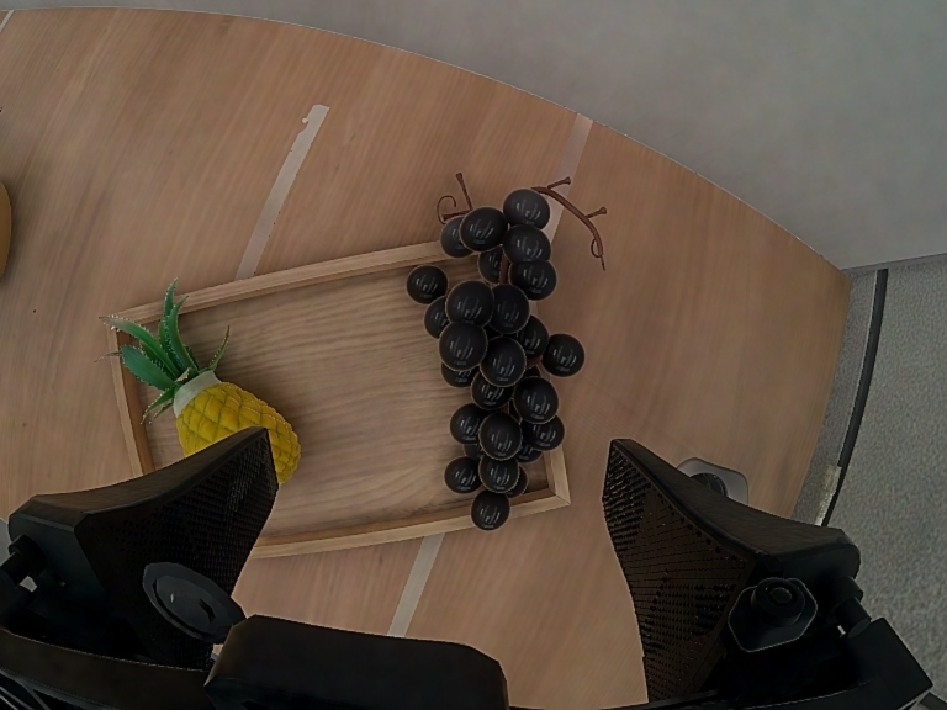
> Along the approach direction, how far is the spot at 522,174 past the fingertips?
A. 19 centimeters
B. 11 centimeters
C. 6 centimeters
A
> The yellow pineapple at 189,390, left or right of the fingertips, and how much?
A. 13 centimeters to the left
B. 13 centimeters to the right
A
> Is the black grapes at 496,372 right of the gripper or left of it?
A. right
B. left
A
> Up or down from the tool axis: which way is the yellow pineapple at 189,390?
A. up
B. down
B
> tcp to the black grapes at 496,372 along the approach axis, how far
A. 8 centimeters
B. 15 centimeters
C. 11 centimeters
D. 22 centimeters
A
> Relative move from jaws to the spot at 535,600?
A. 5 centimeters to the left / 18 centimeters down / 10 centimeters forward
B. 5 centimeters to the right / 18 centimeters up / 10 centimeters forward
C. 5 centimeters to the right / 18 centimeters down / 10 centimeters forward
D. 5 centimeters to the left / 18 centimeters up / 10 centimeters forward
C
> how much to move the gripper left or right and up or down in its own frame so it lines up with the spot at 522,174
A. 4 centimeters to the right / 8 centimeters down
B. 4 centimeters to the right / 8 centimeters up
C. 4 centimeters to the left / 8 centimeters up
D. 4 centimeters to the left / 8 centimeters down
B
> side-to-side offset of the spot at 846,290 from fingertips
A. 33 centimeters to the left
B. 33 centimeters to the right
B
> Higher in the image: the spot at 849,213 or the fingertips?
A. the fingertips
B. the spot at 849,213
B
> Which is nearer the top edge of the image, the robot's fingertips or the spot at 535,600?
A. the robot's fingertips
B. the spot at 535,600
A
